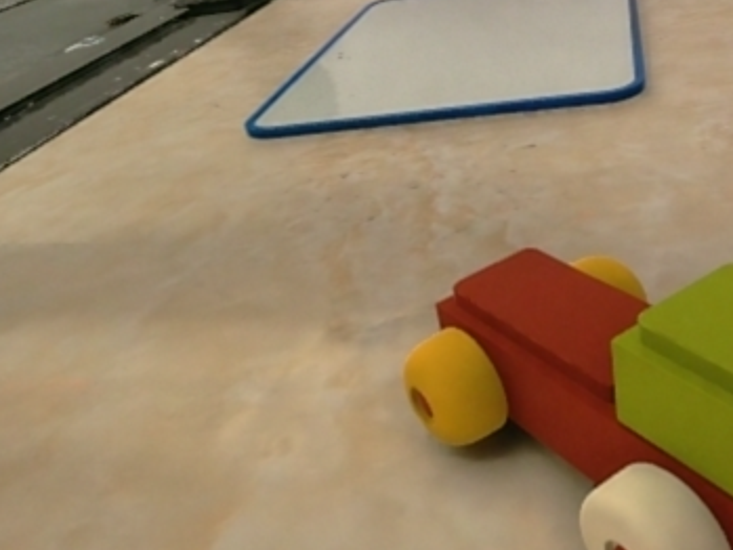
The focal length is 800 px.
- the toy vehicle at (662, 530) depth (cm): 12.8
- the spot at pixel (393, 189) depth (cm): 34.0
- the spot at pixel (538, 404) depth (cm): 17.3
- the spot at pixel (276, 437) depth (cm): 21.5
